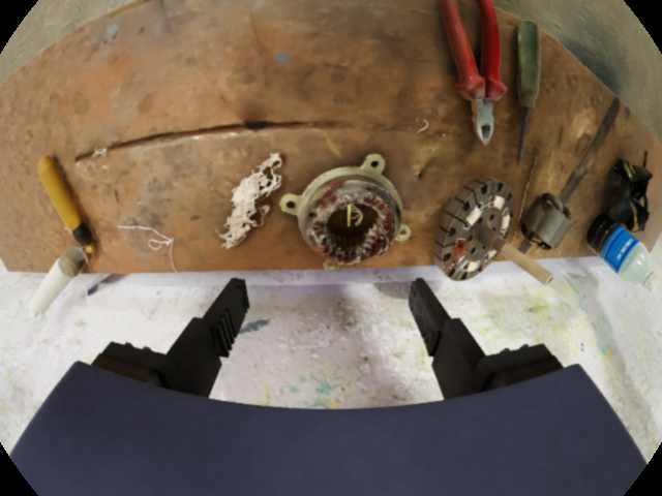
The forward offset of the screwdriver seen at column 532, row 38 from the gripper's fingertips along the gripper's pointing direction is 11 cm.
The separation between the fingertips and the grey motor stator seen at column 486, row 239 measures 22 cm.
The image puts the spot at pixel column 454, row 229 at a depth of 25 cm.
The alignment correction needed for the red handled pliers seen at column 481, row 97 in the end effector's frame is 14 cm to the right and 12 cm up.
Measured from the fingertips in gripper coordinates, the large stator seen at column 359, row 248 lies 3 cm to the right, 4 cm down and 14 cm forward.
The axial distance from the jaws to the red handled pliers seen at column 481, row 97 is 13 cm.
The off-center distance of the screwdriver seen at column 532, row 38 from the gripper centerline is 20 cm to the right.
